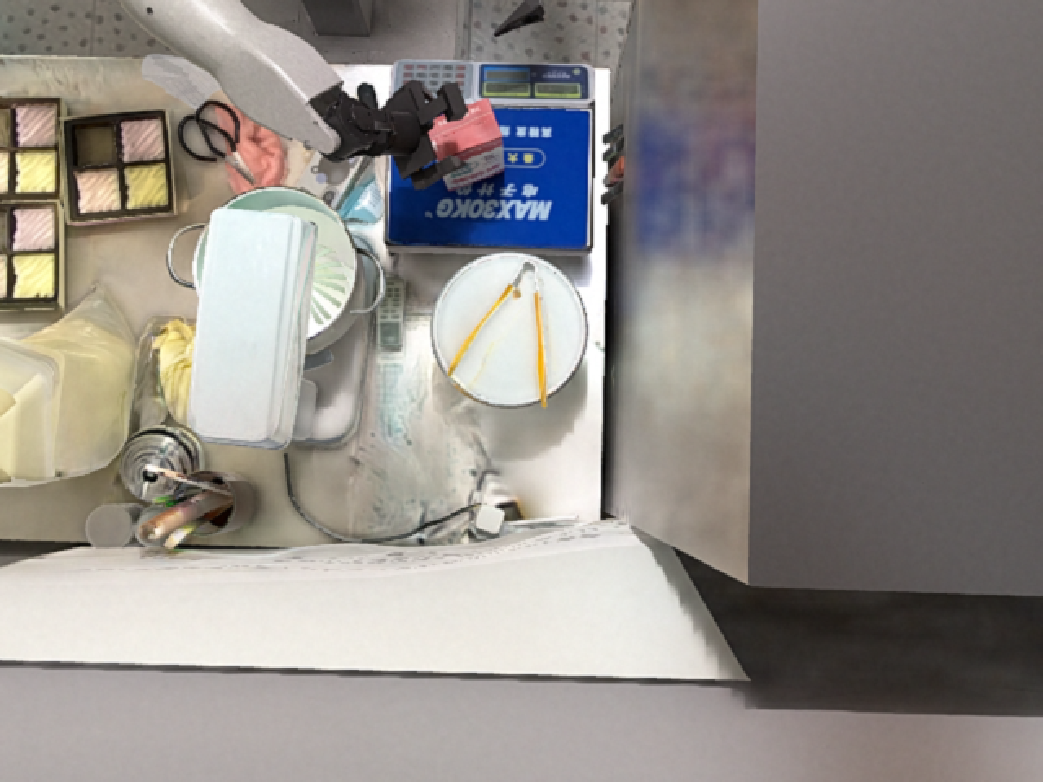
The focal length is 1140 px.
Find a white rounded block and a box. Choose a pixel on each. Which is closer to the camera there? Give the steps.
White rounded block: pixel (250, 338), depth ≈ 149.1 cm
Box: pixel (147, 153), depth ≈ 188.0 cm
Depths: 149.1 < 188.0
Closer: white rounded block
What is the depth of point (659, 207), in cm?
126.7
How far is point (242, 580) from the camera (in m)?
1.326
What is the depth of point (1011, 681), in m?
0.894
